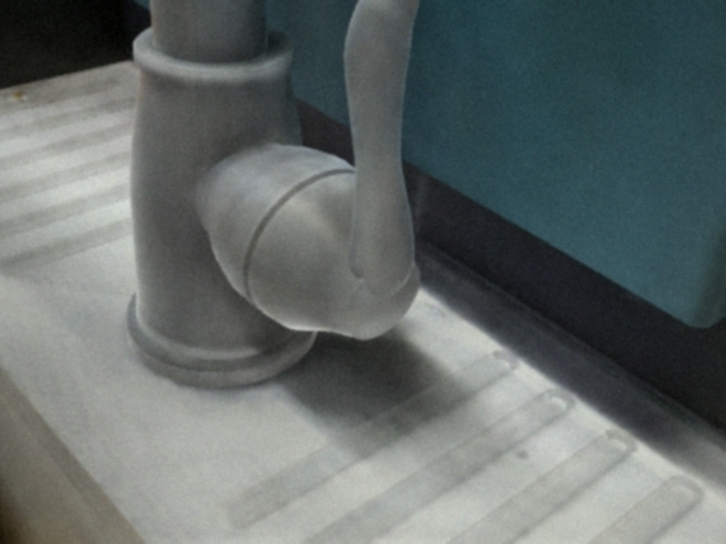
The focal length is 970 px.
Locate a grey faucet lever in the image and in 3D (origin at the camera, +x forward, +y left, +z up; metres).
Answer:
(269, 233), at (0.186, 0.018, 0.007)

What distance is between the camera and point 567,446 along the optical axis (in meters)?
0.220

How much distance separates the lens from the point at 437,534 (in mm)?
198

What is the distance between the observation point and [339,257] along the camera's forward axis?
0.183 meters

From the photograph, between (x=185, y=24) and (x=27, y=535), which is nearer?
(x=185, y=24)

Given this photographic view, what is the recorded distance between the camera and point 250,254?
0.621 feet

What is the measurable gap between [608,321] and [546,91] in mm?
76

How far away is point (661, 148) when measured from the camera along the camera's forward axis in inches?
6.56

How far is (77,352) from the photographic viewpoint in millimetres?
239

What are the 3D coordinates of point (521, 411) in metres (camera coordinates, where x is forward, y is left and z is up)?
(0.230, -0.038, -0.033)

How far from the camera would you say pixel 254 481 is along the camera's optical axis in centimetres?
20.7

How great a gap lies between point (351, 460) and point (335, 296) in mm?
49

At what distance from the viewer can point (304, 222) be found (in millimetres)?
184

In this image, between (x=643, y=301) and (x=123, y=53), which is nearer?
(x=643, y=301)

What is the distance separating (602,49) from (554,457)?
95mm

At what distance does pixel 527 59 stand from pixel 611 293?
73 mm

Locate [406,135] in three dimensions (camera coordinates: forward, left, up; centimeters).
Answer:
(22.1, -1.0, 3.1)

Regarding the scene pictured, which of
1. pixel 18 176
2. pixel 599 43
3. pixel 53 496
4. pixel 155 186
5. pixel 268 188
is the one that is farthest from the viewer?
pixel 18 176
